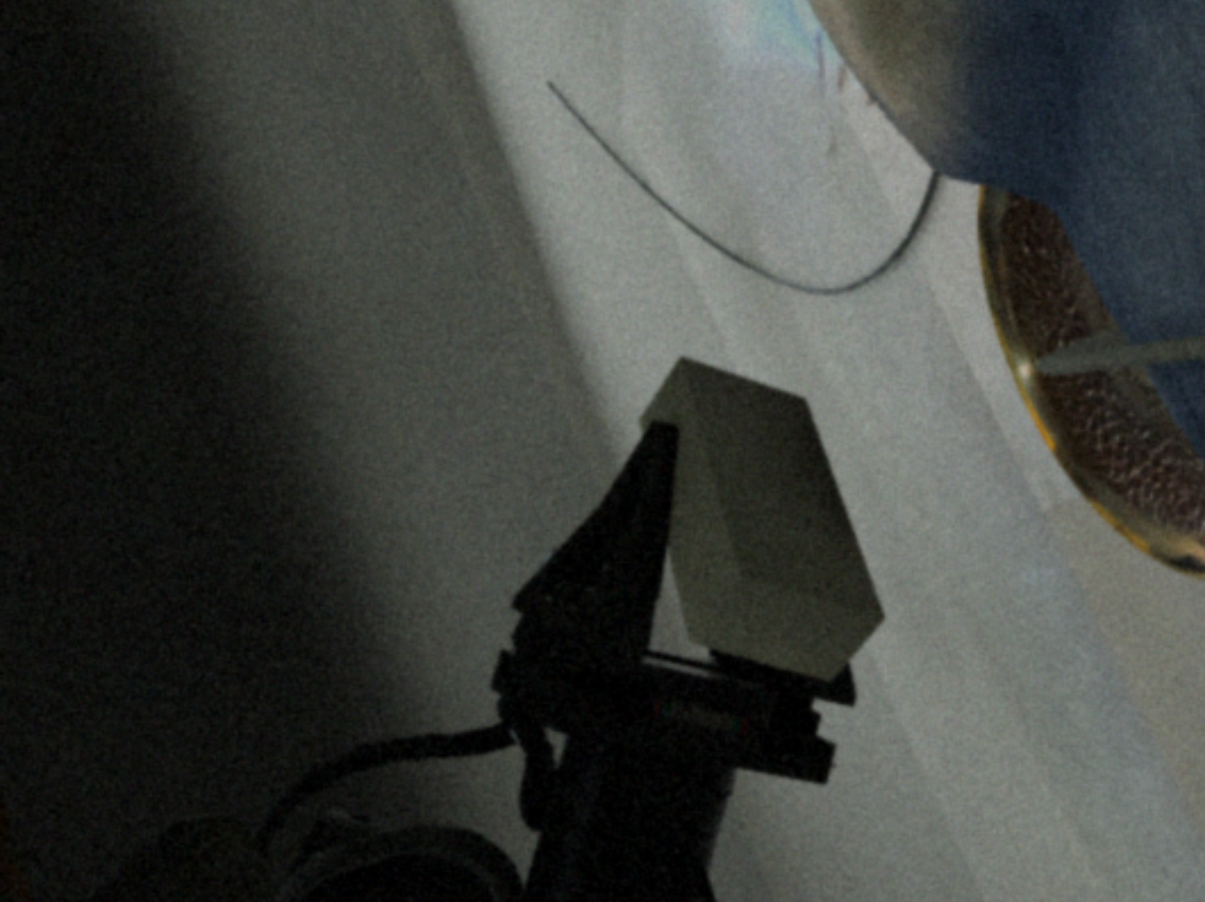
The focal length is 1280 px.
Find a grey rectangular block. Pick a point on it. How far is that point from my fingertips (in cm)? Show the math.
Where the fingertips would meet: pixel (816, 837), depth ~ 9.9 cm
Grey rectangular block: pixel (737, 569), depth ~ 35.9 cm
Forward = object depth - fingertip depth = 35.9 - 9.9 = 26.0 cm
Right of the fingertips ~ -0.4 cm
Down from the fingertips ~ 1.6 cm
Distance = sqrt(forward**2 + right**2 + down**2) = sqrt(26.0**2 + (-0.4)**2 + 1.6**2) = 26.1 cm
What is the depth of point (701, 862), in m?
0.390
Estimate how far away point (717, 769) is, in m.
0.405
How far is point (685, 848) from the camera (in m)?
0.388
